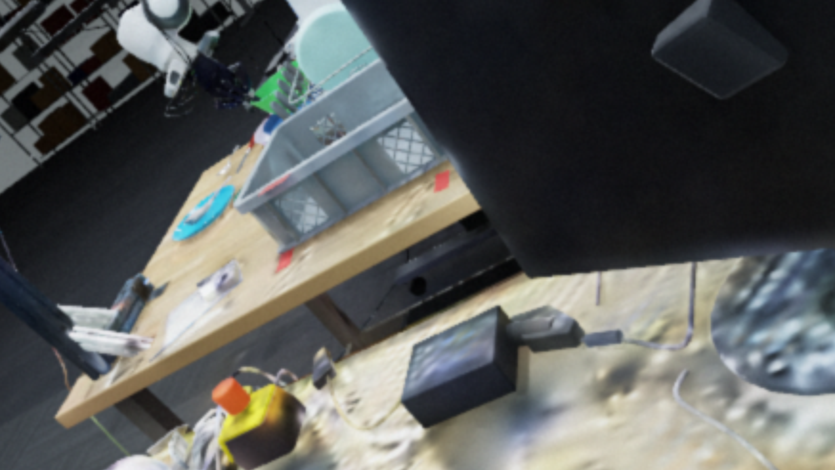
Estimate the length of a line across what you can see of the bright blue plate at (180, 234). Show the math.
True span ~ 17.0 cm
Edges: (178, 240), (233, 186)
Apparent span = sqrt((233 - 178)**2 + (240 - 186)**2) = 77 px
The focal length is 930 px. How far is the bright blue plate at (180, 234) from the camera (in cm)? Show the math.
Distance from the camera = focal length * true span / apparent span = 930 * 17.0 / 77 = 205.3 cm
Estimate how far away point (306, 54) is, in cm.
182.1
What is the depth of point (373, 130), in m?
1.390
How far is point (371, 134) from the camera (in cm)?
139.4
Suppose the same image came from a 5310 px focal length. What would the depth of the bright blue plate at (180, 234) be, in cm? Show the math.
Distance from the camera = focal length * true span / apparent span = 5310 * 17.0 / 77 = 1172.3 cm
